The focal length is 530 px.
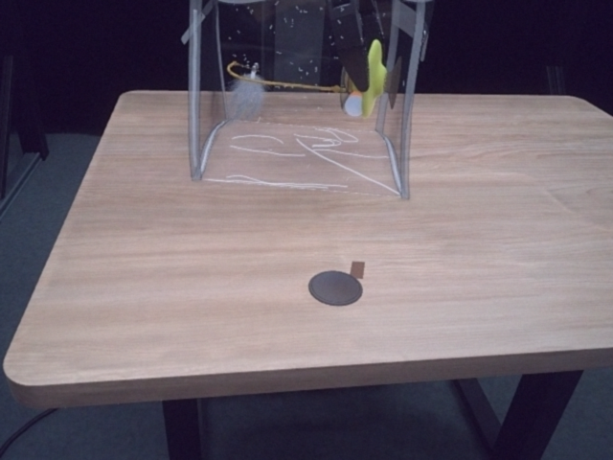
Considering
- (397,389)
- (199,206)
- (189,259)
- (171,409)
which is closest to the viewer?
(189,259)

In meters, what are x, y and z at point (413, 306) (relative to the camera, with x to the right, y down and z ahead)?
(0.090, 0.064, 0.450)

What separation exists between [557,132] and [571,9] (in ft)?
5.26

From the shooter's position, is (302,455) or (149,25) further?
(149,25)

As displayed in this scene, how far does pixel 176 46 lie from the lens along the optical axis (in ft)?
7.18

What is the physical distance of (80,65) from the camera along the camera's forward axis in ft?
7.09

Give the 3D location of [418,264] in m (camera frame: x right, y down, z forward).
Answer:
(0.105, 0.033, 0.501)

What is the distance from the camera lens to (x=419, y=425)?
3.830 ft

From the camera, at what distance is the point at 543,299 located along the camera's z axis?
1.537 feet

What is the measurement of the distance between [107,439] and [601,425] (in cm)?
107.2

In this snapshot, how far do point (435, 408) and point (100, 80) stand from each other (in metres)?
1.82

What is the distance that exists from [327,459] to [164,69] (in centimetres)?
171.5

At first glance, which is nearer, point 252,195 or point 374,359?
point 374,359

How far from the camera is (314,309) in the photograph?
44.0 centimetres

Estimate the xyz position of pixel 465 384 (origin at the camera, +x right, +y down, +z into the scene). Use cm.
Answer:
(36.7, 35.6, 122.9)

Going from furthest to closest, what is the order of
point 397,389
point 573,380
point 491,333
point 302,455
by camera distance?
point 397,389, point 302,455, point 573,380, point 491,333

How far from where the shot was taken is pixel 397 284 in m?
0.47

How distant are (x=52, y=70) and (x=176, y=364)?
2.17 metres

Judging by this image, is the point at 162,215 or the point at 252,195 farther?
the point at 252,195

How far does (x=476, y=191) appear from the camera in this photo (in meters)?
0.63

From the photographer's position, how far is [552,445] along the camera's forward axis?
3.755 feet

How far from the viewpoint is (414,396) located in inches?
48.56
